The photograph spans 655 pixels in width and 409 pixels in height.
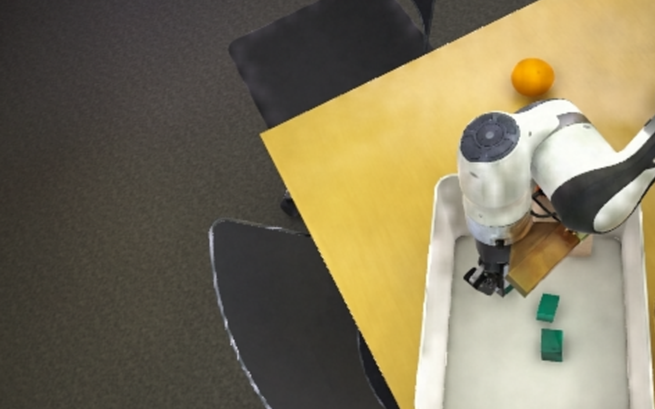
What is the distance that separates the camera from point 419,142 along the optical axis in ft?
4.759

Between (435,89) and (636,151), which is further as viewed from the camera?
(435,89)

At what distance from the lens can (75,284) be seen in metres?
2.737

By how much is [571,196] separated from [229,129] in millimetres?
2165

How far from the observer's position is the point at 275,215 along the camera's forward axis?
2702 millimetres

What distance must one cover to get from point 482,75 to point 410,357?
0.573 meters

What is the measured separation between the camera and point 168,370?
8.106 feet

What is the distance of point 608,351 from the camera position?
1.152 meters

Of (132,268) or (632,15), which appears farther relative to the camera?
(132,268)

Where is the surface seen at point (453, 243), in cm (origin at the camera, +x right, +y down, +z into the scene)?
(20.2, 6.3, 129.8)

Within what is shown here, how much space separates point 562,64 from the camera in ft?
4.839

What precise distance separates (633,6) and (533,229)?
692 mm

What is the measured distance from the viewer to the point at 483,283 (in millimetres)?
1123

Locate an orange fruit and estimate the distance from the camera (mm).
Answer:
[536, 71], 1404 mm

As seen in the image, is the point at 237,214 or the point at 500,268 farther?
the point at 237,214

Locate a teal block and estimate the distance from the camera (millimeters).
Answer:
(554, 348), 1143 millimeters

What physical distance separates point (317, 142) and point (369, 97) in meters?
0.136

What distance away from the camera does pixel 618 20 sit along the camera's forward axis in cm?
150.4

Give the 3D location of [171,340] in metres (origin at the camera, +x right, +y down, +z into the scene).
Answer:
(-0.480, 0.419, 2.528)
